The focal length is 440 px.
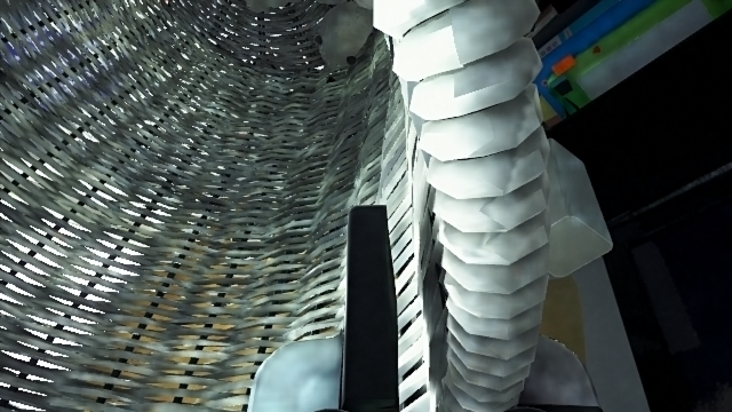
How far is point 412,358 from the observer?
9.3 centimetres

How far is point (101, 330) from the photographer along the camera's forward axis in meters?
0.211

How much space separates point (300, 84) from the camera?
32.6 cm

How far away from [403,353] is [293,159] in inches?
7.70

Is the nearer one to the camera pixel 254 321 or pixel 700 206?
pixel 254 321

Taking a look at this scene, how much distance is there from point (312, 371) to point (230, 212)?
0.700ft

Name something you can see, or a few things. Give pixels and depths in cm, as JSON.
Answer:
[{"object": "grey wicker basket", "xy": [438, 93], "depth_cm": 2.5}]

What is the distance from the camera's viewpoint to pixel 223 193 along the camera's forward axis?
267 mm

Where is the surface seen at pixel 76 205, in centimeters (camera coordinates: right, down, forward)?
(-15.8, 0.0, 23.9)

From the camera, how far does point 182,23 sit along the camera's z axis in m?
0.328

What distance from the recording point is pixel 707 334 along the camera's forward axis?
53.2cm

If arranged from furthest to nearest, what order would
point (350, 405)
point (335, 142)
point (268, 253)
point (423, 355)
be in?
point (335, 142) > point (268, 253) > point (423, 355) > point (350, 405)

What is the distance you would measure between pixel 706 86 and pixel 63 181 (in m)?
0.810

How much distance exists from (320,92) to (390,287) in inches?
10.42

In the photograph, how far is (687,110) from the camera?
0.682m

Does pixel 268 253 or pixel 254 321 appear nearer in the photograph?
pixel 254 321

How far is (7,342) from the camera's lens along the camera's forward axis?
0.200 m

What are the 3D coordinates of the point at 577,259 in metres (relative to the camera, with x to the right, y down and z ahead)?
(0.309, 0.078, 0.640)
